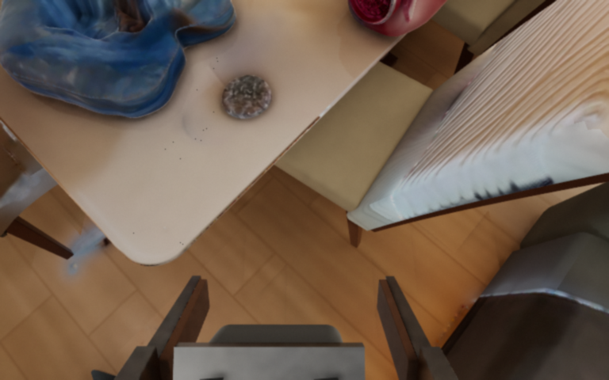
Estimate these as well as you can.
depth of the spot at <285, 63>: 49.2 centimeters.
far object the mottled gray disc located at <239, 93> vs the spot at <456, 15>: The spot at <456, 15>.
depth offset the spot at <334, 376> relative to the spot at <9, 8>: -41.2 centimeters.
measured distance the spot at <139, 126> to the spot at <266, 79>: 17.7 centimeters.
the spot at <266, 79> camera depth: 48.3 centimeters.
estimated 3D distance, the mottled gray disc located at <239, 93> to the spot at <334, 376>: 45.2 centimeters.
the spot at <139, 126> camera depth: 45.9 centimeters.
